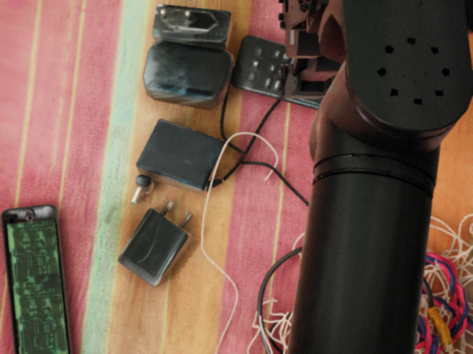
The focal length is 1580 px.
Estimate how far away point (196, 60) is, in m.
1.322
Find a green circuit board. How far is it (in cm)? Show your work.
Location: (47, 330)
Edges: (13, 291), (61, 286)
Apparent size = √((61 − 13)² + (291 − 286)²) = 48 px
Real size ≈ 4.0 cm
Distance = focal length × real size ÷ apparent size = 1580 × 4.0 ÷ 48 = 131.7 cm
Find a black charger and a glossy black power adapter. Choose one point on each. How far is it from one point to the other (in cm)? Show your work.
Black charger: pixel (154, 263), depth ≈ 131.8 cm
Glossy black power adapter: pixel (198, 68), depth ≈ 132.2 cm
Gap across the image ≈ 16.7 cm
Depth gap = 132.2 − 131.8 = 0.4 cm
Distance = √(gap across the image² + depth gap²) = √(16.7² + 0.4²) = 16.7 cm
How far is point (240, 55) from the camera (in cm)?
135.4
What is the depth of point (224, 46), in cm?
134.7
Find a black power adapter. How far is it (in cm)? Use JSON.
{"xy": [181, 146], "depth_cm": 131.3}
